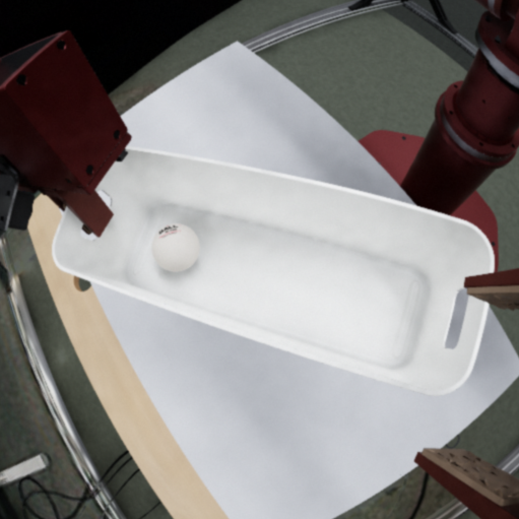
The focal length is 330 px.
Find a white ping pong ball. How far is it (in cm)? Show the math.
Pixel: (172, 252)
Edges: (158, 230), (192, 264)
Apparent span = √((192 - 158)² + (264 - 230)²) = 48 px
Real span ≈ 3.9 cm
Distance = focal length × real span / apparent span = 330 × 3.9 / 48 = 26.8 cm
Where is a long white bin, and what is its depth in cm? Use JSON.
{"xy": [340, 276], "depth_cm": 25.2}
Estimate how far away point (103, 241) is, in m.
0.265
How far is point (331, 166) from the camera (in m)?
0.477
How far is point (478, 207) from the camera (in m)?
0.751
